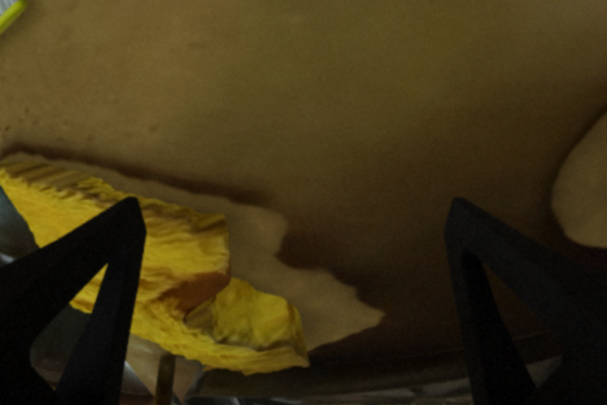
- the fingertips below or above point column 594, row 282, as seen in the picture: Above
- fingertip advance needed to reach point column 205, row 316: 0.050 metres
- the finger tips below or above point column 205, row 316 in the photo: Above
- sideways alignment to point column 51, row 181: 0.139 metres left
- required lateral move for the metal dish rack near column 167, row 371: Left
